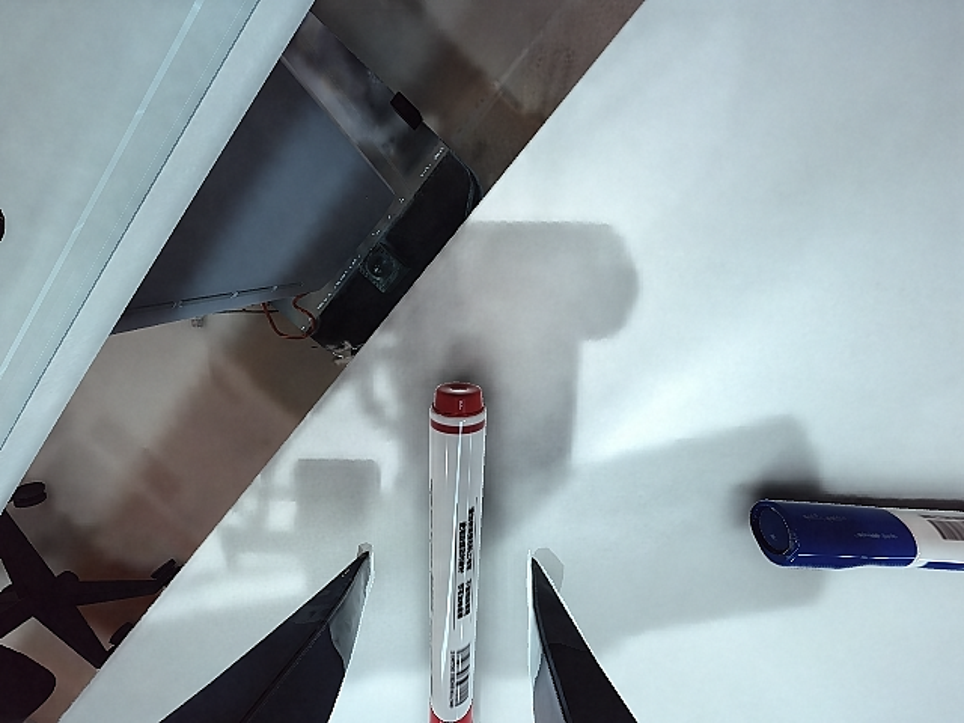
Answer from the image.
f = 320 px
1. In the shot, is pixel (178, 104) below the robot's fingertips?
no
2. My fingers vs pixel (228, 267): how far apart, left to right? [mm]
left 294 mm
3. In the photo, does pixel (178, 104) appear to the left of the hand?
yes
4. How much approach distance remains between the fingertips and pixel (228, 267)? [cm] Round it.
30 cm
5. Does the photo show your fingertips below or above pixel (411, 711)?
above
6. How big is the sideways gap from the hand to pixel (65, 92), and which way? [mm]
left 102 mm
